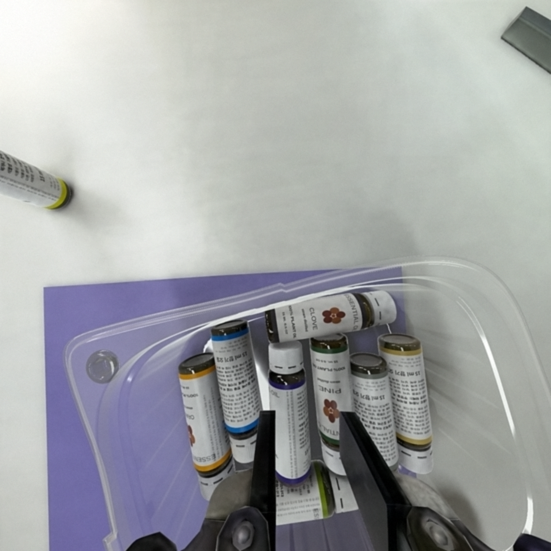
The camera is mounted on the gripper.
What side-to-side motion aligns the claw with the vial at column 239, row 401? Tell me briefly.
Looks like 35 millimetres to the left.
How far is it from the fingertips to the surface at column 533, row 291? Tell me briefly.
199 millimetres from the fingertips.
How far from the tips of my gripper is the surface at column 93, row 200? Tell me briefly.
About 201 millimetres.
Forward gap along the gripper's axis between gripper tips and the vial at column 239, row 401? Tell me briefly.
Around 18 millimetres forward.
What direction, left or right, puts the gripper in line with the surface at column 31, row 137? Tell me briefly.
I'm going with left.
Work out how far the surface at column 31, row 137 is from the camera's viewpoint. Tell me briefly.
Estimated at 135 millimetres.
